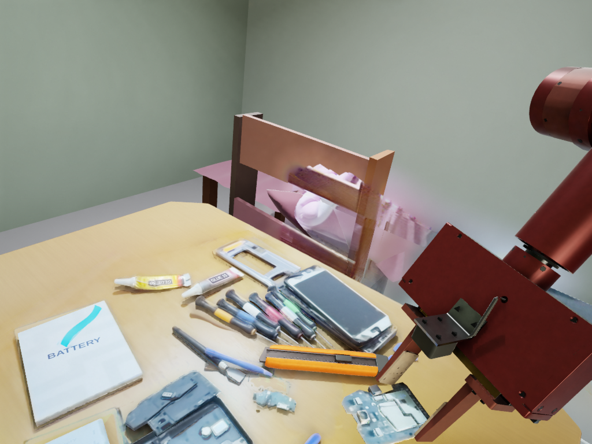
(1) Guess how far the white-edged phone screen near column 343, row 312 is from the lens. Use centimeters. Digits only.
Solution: 52.7
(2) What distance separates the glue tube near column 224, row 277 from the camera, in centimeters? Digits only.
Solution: 57.5
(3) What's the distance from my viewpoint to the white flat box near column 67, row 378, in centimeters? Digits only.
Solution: 39.8
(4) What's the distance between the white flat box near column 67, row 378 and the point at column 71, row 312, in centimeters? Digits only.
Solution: 11.4
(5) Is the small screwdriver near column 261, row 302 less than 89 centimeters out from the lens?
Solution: yep
